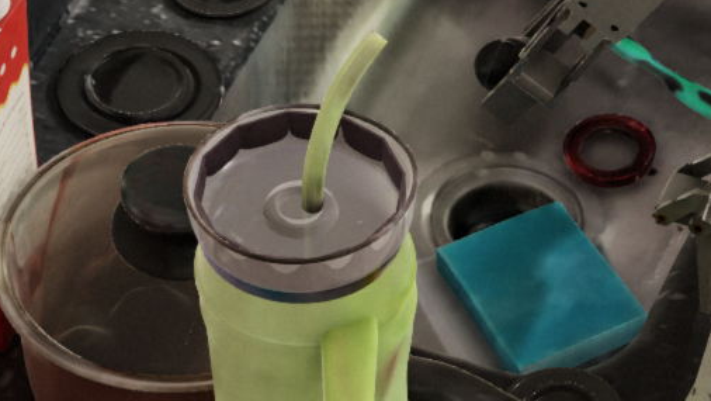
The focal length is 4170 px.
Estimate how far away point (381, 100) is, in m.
2.56
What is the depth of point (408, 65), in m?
2.58
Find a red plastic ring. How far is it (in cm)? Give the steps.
Pixel: (648, 142)
Edge pixels: (563, 151), (656, 151)
Apparent span = 656 - 563 = 93 px
Real span: about 5.6 cm
Distance from the camera = focal length * real span / apparent span = 4170 * 5.6 / 93 = 251.1 cm
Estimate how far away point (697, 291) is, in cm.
226.2
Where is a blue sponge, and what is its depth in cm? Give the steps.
Pixel: (562, 300)
Edge pixels: (479, 331), (598, 251)
Apparent span = sqrt((598 - 479)^2 + (331 - 251)^2) = 143 px
Real span: about 8.6 cm
Distance from the camera = focal length * real span / apparent span = 4170 * 8.6 / 143 = 250.8 cm
